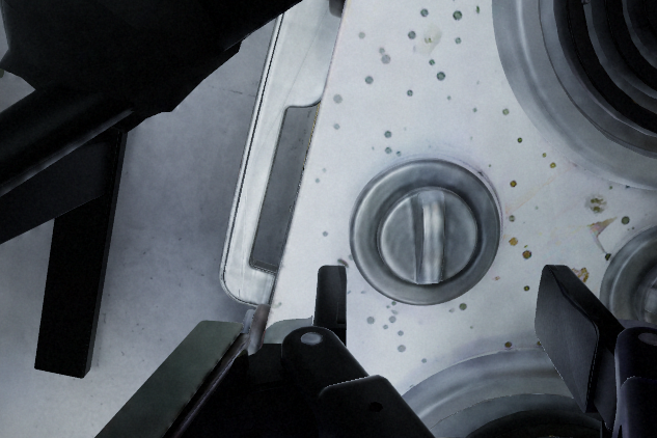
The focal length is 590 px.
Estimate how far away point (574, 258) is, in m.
0.214
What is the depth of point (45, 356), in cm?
78.9
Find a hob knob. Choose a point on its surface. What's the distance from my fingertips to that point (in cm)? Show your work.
Where the fingertips would meet: pixel (438, 287), depth ≈ 16.9 cm
Hob knob: pixel (432, 215), depth ≈ 18.9 cm
Ahead = object depth - fingertip depth = 18.9 - 16.9 = 2.0 cm
Right of the fingertips ≈ 0.2 cm
Down from the fingertips ≈ -2.1 cm
Straight-line distance = sqrt(ahead^2 + right^2 + down^2) = sqrt(2.0^2 + 0.2^2 + (-2.1)^2) = 2.9 cm
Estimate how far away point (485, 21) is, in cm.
19.6
